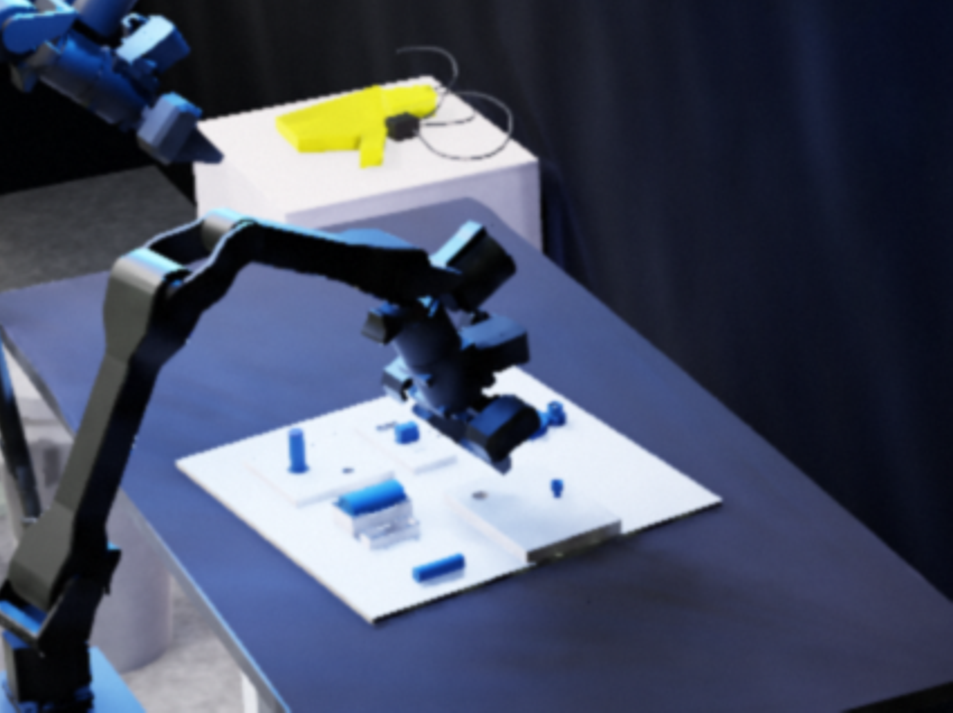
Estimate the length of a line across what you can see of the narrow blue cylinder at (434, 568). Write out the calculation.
True size ≈ 5.1 cm
Edges: (412, 576), (463, 559)
Apparent size = sqrt((463 - 412)^2 + (576 - 559)^2) = 54 px
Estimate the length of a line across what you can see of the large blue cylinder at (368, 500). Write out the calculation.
True size ≈ 6.1 cm
Edges: (343, 509), (403, 489)
Apparent size = sqrt((403 - 343)^2 + (509 - 489)^2) = 63 px
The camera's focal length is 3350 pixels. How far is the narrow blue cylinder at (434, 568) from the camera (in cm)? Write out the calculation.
Depth = focal length * true size / apparent size = 3350 * 5.1 / 54 = 316.4 cm
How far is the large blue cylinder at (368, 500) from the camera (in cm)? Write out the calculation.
Depth = focal length * true size / apparent size = 3350 * 6.1 / 63 = 324.4 cm
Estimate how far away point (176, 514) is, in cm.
321.0
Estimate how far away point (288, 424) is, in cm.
337.2
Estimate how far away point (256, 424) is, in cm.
337.6
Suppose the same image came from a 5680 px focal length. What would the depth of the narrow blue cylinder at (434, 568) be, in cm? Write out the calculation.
Depth = focal length * true size / apparent size = 5680 * 5.1 / 54 = 536.4 cm
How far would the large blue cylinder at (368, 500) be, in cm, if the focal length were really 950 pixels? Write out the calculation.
Depth = focal length * true size / apparent size = 950 * 6.1 / 63 = 92.0 cm
